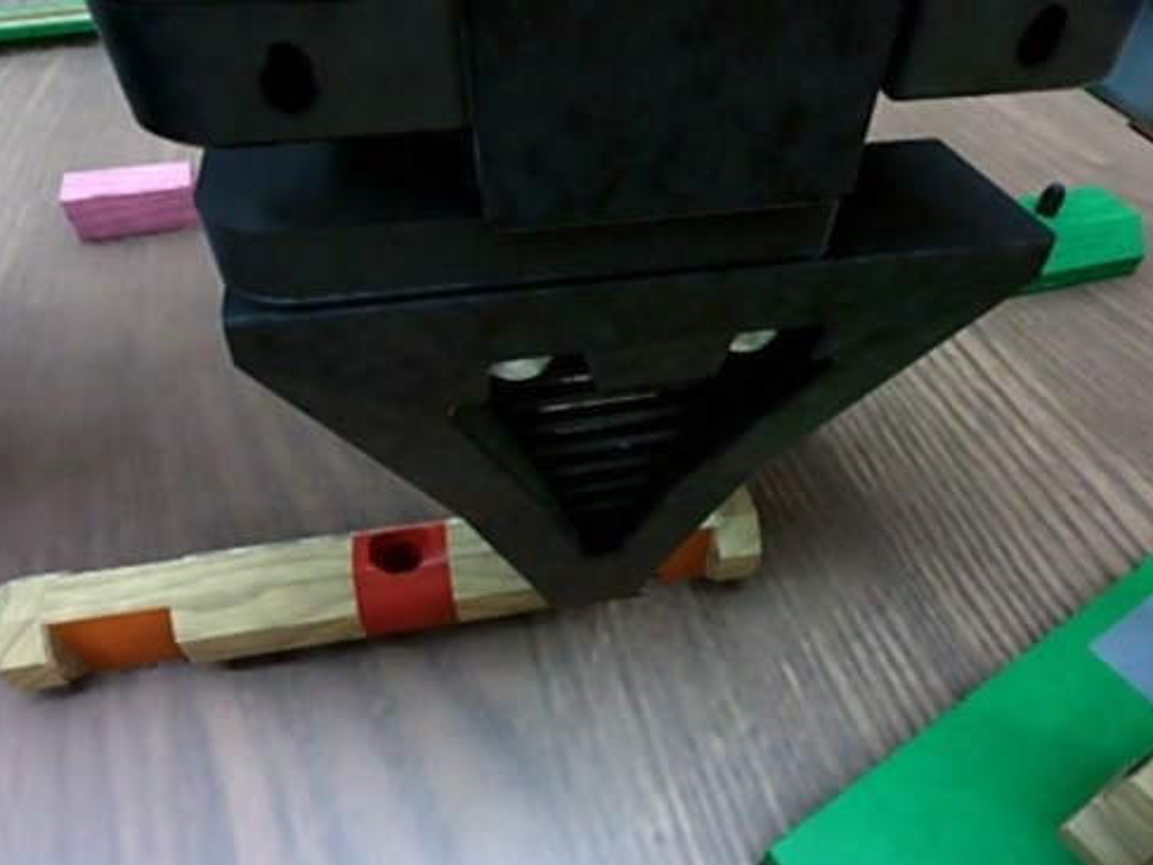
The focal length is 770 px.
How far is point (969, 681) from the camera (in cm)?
15.8
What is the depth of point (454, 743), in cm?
14.6
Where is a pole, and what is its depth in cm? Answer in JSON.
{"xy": [140, 202], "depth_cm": 24.7}
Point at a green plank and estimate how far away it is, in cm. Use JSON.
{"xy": [46, 31], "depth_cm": 34.7}
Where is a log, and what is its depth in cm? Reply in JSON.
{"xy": [133, 615], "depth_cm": 14.1}
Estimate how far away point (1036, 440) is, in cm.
20.6
